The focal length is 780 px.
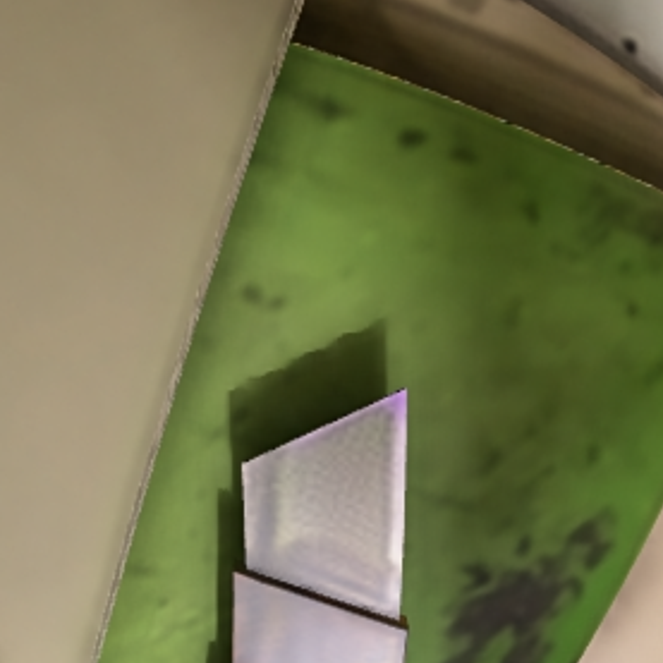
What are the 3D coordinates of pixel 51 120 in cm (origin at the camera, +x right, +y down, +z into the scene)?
(-2.9, -2.3, 7.7)

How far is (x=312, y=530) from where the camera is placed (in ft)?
0.286

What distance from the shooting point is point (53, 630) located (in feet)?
0.289

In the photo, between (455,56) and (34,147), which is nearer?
(34,147)

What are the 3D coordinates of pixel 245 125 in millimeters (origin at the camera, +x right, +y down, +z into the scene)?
(-9, -21, 79)

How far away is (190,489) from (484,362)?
0.039 metres

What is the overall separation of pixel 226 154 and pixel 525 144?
0.115ft

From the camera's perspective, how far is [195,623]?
98 mm

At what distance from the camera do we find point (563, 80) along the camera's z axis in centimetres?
10.3

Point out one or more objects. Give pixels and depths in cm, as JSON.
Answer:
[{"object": "red utility knife", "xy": [338, 601], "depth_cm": 8.9}]

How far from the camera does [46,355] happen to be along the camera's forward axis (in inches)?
3.22

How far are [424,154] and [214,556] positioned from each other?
0.056 m

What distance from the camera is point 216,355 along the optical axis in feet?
0.300

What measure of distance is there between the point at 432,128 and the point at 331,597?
0.056 metres

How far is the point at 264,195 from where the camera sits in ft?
0.289

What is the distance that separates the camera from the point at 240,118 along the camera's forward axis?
78 millimetres
